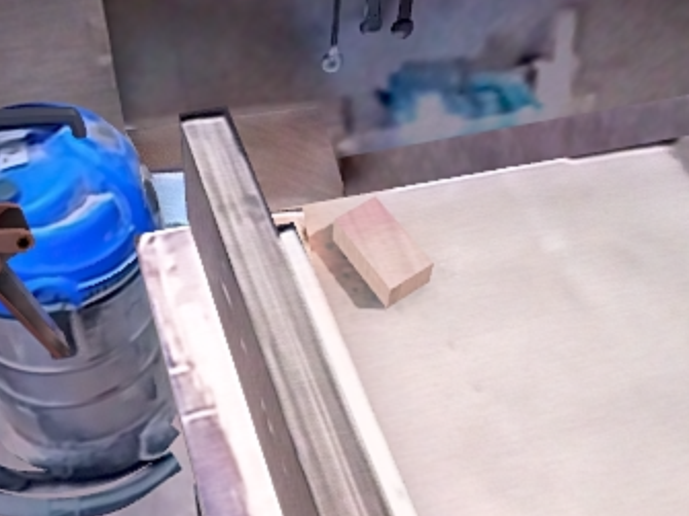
> Hey, which is nearer the camera, point column 103, row 136 or the pinkish wooden block @ column 363, row 235?
The pinkish wooden block @ column 363, row 235.
> What is the depth value of point column 101, row 33?
1584 mm.
> Quick one: depth of point column 416, row 208?
796 mm.
